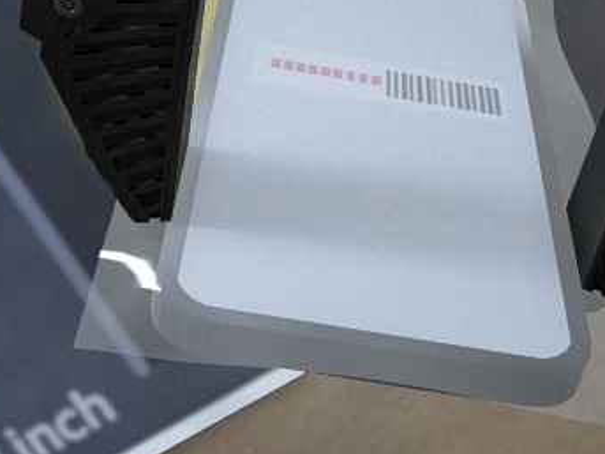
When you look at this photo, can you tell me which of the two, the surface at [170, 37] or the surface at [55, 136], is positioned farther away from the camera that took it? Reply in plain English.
Looking at the surface at [170, 37] and the surface at [55, 136], the one further back is the surface at [55, 136].
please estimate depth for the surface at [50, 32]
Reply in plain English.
From where the picture was taken, the surface at [50, 32] is about 9.1 inches away.
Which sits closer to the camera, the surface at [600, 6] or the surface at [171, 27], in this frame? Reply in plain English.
Of the surface at [600, 6] and the surface at [171, 27], the shallower in depth is the surface at [171, 27].
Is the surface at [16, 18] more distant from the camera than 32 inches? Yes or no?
no
